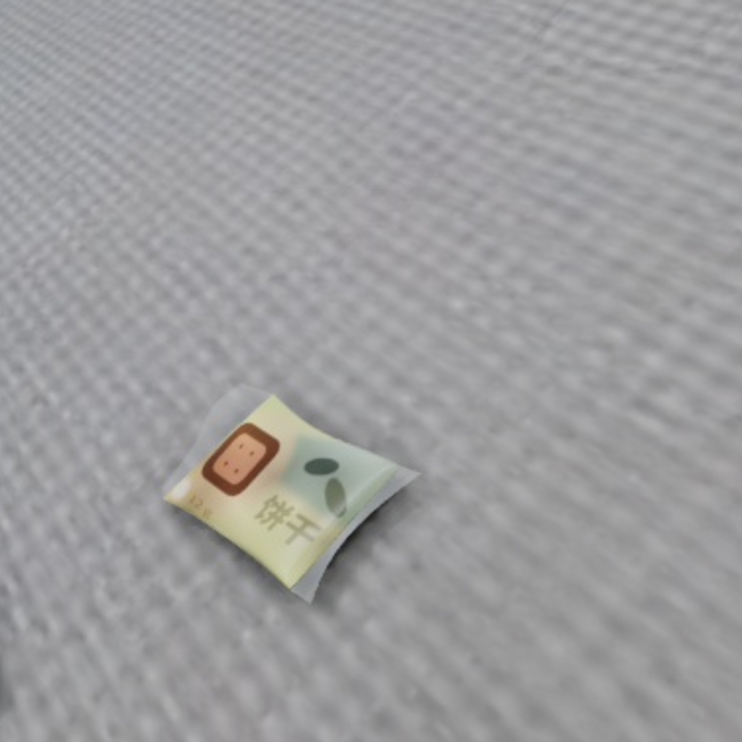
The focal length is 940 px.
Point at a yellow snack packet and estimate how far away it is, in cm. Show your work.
Position in the image: (302, 522)
Edges: (239, 547), (322, 431)
Size in pixels = sqrt((322 - 239)^2 + (547 - 431)^2) = 143 px
True size ≈ 3.8 cm
Distance = focal length * true size / size in pixels = 940 * 3.8 / 143 = 25.0 cm
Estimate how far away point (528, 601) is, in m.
0.21
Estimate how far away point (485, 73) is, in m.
0.34
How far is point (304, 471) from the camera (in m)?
0.25
